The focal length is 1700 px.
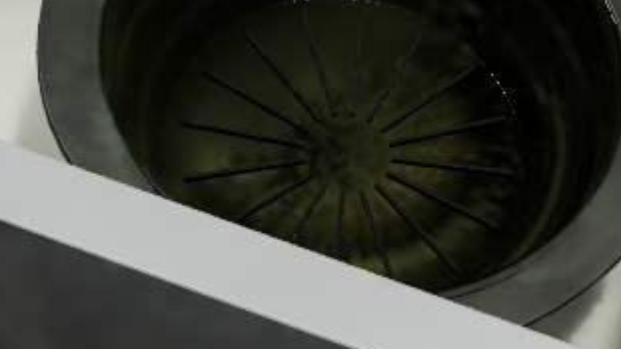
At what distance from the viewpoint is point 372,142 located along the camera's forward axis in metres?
0.551

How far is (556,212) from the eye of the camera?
0.519 metres

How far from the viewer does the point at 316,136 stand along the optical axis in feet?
1.803

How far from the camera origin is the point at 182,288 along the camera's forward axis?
36.8 centimetres

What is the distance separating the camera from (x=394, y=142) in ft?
1.798

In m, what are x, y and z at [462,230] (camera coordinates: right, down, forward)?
(0.048, 0.018, 0.535)

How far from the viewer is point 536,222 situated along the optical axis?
52.6 centimetres

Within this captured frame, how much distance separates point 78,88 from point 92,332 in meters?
0.102

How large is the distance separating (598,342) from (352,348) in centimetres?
18.2

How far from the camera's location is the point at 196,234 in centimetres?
37.4

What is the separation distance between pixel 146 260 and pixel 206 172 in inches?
6.51

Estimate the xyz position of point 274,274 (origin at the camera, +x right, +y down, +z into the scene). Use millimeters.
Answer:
(-8, 22, 370)

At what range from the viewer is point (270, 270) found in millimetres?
370

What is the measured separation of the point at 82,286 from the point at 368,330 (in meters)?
0.068

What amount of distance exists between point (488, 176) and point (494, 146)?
0.011m

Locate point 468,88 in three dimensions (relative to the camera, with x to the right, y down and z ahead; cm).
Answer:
(5.2, -2.8, 56.1)

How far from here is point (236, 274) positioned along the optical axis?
37.0 cm

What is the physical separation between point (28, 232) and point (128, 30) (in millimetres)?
163
